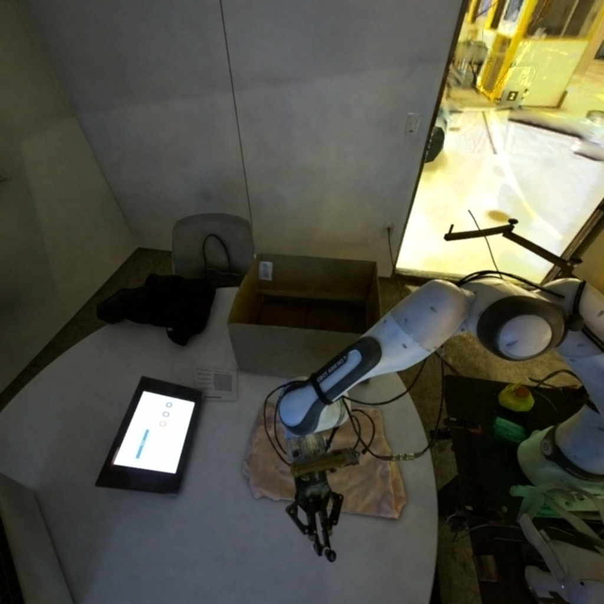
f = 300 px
depth from camera for the black jacket at column 168, row 305
Answer in a sentence.
=> The black jacket at column 168, row 305 appears at a camera distance of 1.102 m.
Estimate, in the real 3D scene, the distance from the tablet screen at column 163, row 453 to the black jacket at column 168, row 305. Answer in a sentence.
=> The black jacket at column 168, row 305 lies at a distance from the tablet screen at column 163, row 453 of about 0.497 m.
Kindly provide the distance between the stop button at column 519, row 395 and the spot at column 296, row 302. Answer in a sentence.
=> The vector from the stop button at column 519, row 395 to the spot at column 296, row 302 has a length of 0.833 m.
Tell me how far into the scene the printed paper card at column 222, row 381 sits, measured from the camera. Answer in a sentence.
=> The range from the camera to the printed paper card at column 222, row 381 is 1.045 m.
